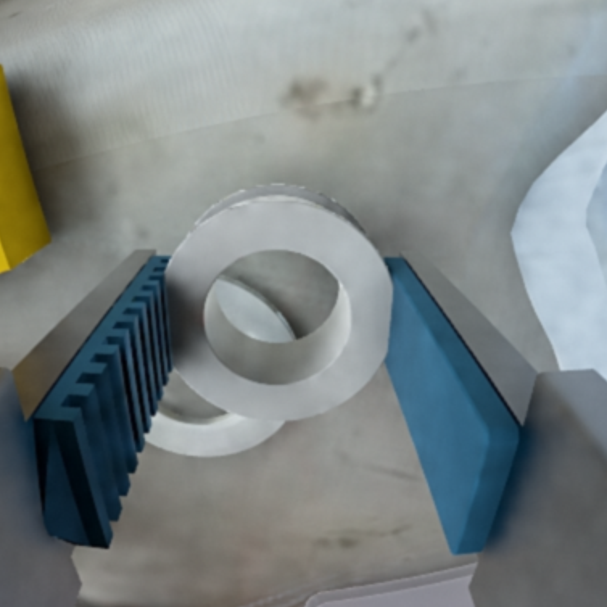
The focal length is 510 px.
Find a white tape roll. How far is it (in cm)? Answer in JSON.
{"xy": [327, 361], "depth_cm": 8.1}
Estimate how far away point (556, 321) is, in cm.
9.3
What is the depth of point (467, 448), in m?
0.04
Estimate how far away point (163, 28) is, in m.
0.10
